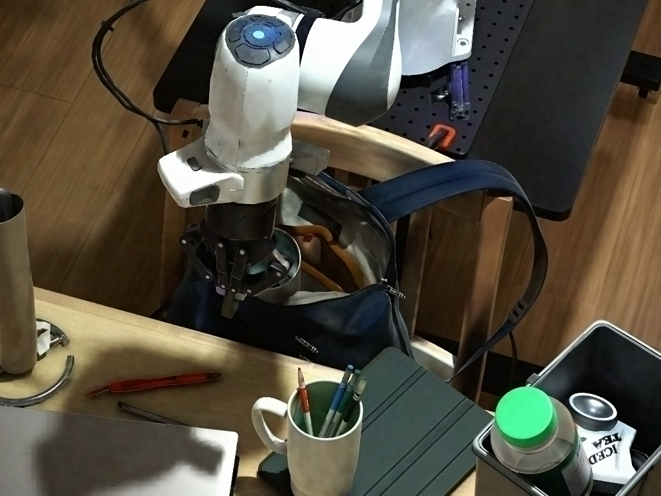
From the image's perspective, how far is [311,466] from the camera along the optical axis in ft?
7.339

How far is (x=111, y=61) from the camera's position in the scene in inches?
153.30

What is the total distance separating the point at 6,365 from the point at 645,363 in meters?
0.808

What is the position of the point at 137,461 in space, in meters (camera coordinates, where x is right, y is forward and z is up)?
(-0.222, 2.287, -0.245)

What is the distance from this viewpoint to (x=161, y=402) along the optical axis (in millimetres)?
2418

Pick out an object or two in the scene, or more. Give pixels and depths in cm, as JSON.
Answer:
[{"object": "green writing utensil", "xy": [351, 385], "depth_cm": 222.5}, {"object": "silver holder", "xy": [57, 383], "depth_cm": 242.0}, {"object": "red pen", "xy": [198, 378], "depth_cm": 243.1}]

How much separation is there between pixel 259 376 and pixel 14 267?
35.2cm

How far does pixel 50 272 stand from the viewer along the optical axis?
3541 millimetres

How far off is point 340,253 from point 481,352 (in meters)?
0.259

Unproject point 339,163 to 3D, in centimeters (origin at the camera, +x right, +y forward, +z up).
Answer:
(1.1, 261.2, 11.2)

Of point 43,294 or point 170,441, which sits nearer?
point 170,441

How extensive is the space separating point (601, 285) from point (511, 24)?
856mm

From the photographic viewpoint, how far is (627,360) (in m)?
2.067

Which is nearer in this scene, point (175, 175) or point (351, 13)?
point (175, 175)

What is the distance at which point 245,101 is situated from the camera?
193.7 centimetres

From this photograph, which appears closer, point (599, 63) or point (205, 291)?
point (205, 291)

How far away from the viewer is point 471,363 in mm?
2702

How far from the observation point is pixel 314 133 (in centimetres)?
259.2
